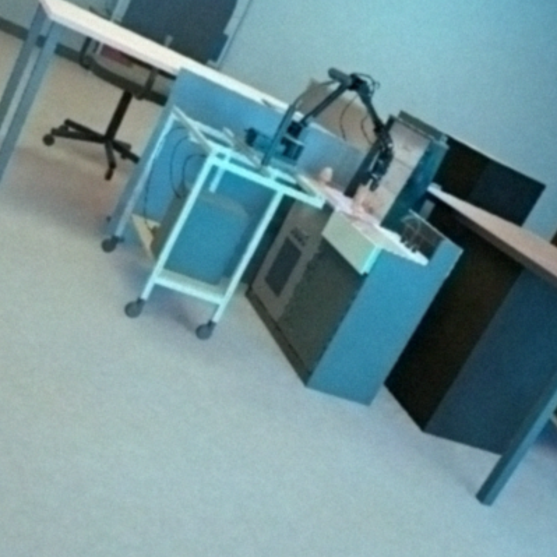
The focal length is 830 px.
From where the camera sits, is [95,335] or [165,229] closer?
[95,335]

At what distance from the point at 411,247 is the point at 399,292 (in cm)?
22.1

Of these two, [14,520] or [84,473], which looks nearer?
[14,520]

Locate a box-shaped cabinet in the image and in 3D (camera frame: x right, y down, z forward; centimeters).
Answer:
(314, 328), at (12.3, 17.2, 286.9)

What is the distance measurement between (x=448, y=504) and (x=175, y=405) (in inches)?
35.35

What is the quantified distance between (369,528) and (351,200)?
149.4 centimetres

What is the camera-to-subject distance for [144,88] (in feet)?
12.712

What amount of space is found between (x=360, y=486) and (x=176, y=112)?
140.4 cm

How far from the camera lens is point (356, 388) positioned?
9.466ft

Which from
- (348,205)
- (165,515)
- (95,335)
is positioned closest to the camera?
(165,515)

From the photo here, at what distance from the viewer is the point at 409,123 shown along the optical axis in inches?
124.78

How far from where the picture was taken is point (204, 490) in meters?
1.930

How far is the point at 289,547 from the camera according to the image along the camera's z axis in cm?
189.4

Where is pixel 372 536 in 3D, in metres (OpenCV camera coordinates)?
(0.233, 0.648, 2.125)

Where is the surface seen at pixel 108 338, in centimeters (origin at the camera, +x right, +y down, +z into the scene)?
(-49.8, 17.6, 240.2)

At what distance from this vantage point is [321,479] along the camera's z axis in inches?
89.35

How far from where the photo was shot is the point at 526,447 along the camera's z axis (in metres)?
2.599

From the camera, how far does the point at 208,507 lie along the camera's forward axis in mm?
1876
